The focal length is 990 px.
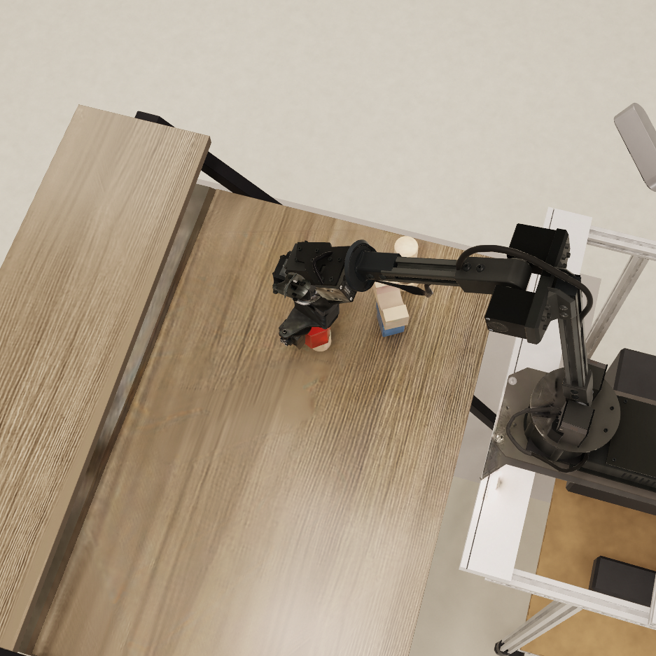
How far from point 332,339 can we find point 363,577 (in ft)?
0.986

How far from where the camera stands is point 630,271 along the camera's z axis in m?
1.386

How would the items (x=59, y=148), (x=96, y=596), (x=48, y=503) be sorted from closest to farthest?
(x=48, y=503) < (x=96, y=596) < (x=59, y=148)

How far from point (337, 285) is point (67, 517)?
0.386m

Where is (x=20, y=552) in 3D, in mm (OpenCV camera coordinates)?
(-321, 235, 1038)

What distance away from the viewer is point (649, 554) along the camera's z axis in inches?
66.39

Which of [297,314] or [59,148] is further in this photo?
[59,148]

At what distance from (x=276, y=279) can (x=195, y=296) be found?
238 millimetres

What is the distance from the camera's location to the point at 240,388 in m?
1.242

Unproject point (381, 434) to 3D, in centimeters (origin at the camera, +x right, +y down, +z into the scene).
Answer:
(6.6, 13.1, 121.4)

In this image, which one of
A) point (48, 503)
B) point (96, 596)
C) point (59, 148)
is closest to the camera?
point (48, 503)

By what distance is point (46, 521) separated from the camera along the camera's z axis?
105.0 centimetres

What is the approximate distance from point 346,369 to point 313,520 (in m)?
0.195

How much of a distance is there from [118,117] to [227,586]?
592 mm

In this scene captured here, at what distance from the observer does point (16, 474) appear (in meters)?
1.071

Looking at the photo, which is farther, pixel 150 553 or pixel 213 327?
pixel 213 327

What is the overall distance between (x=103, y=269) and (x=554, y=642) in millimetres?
988

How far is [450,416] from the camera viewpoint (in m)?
1.221

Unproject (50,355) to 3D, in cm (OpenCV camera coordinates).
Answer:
(-31.5, 3.1, 112.4)

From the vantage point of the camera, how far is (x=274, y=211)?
1.341 meters

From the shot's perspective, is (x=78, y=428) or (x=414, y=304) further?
(x=414, y=304)

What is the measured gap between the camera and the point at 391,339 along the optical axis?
126.3 cm

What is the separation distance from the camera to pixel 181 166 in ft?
3.995
